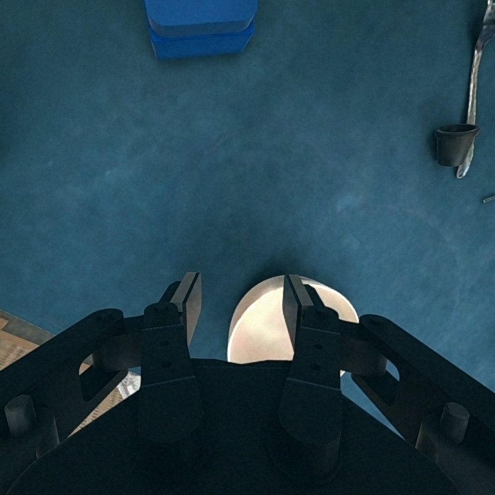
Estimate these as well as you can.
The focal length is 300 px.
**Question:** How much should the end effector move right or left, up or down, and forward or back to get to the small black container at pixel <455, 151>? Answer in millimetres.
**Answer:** 184 millimeters to the right, 73 millimeters up, 128 millimeters forward

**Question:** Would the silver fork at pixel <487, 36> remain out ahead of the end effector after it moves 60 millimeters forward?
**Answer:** Yes

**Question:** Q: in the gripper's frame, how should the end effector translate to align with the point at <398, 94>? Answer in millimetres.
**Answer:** 133 millimeters to the right, 120 millimeters up

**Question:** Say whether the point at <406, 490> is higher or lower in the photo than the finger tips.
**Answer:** Lower

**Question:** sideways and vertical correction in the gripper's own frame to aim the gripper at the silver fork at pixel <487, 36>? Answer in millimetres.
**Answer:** 201 millimeters to the right, 164 millimeters up

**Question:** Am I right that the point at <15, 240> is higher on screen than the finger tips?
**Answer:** Yes

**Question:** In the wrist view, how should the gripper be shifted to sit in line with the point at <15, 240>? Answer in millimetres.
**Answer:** 175 millimeters to the left, 6 millimeters up

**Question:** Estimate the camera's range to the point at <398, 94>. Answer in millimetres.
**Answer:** 254 millimeters

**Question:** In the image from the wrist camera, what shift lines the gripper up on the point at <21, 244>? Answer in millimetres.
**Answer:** 173 millimeters to the left, 3 millimeters up

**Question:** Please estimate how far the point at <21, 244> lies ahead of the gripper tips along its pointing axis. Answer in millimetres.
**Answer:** 84 millimeters

